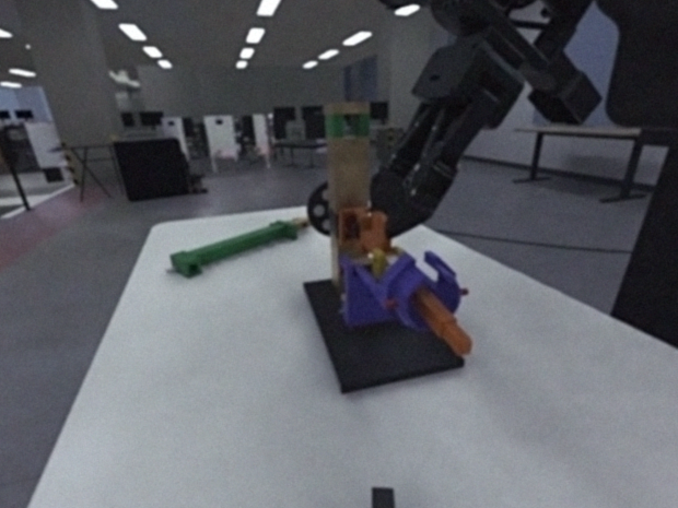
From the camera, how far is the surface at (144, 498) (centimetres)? Approximately 24.0 cm.
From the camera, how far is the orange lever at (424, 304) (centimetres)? Approximately 26.0 cm.
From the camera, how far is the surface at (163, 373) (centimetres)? Approximately 35.9 cm.
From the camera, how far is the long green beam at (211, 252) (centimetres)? Approximately 61.4 cm.
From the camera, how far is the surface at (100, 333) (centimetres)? Approximately 180.5 cm.
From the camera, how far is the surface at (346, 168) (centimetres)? Approximately 42.0 cm.
